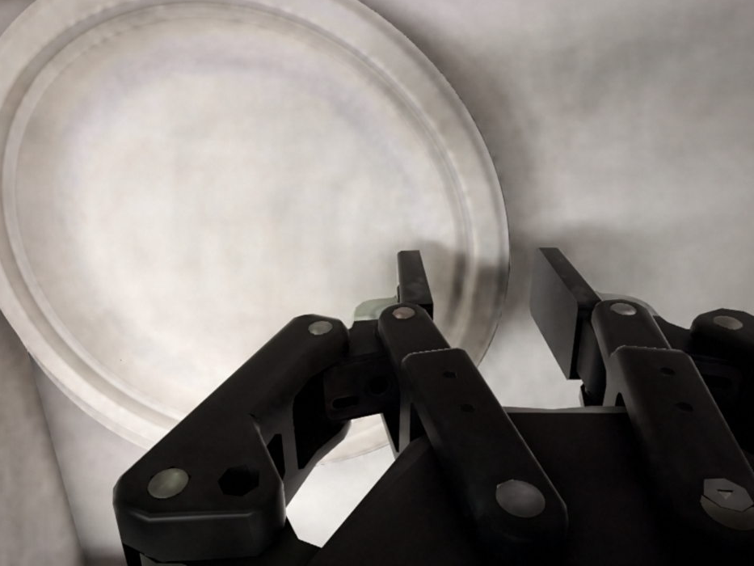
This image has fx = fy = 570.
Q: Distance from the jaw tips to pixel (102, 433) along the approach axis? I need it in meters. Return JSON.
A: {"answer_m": 0.048}
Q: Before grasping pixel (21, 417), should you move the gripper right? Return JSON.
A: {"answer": false}
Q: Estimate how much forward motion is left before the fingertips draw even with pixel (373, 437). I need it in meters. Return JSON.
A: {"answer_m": 0.006}
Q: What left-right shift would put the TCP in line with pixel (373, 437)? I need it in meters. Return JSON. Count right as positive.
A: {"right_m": -0.029}
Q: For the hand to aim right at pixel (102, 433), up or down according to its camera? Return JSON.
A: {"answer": "down"}
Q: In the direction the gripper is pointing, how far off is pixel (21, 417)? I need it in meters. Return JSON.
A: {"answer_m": 0.036}
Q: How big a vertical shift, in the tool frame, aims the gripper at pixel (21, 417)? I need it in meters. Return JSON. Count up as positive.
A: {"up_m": -0.087}
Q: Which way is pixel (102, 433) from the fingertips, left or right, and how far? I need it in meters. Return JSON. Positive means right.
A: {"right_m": -0.153}
